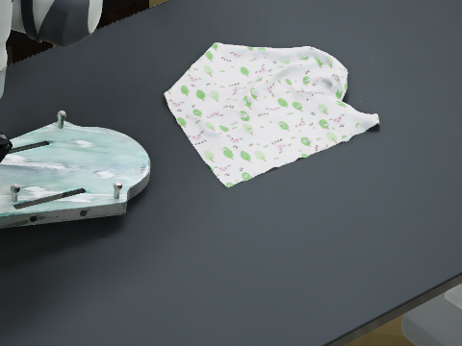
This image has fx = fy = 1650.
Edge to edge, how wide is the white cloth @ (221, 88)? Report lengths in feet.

0.8ft

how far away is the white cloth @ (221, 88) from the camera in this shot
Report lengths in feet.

7.7ft

